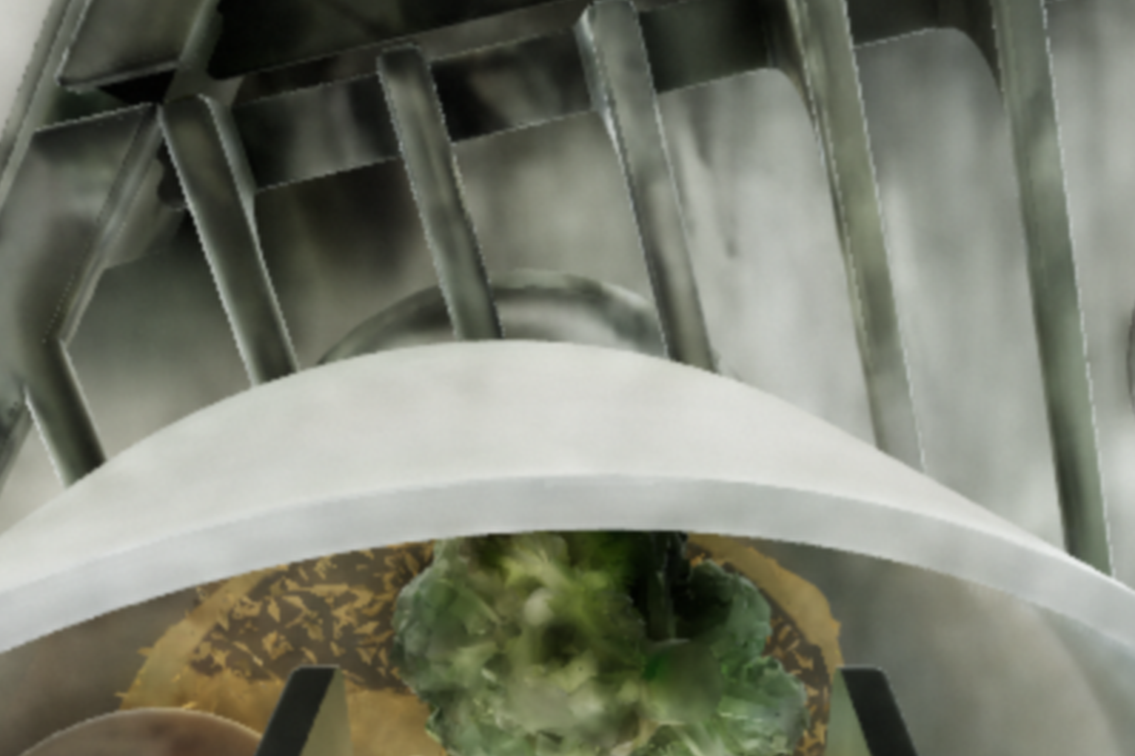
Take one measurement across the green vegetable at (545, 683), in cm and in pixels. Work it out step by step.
Physical size ≈ 6.1 cm
Edge pixels: (410, 688), (792, 674)
Apparent size = √((792 − 410)² + (688 − 674)²) = 382 px
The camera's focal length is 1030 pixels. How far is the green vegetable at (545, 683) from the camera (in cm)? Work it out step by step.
Depth = focal length × physical size ÷ apparent size = 1030 × 6.1 ÷ 382 = 16.4 cm
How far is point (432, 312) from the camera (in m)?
0.232
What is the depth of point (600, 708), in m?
0.151
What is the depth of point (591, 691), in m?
0.150
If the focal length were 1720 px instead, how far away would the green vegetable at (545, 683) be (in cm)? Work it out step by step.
Depth = focal length × physical size ÷ apparent size = 1720 × 6.1 ÷ 382 = 27.5 cm
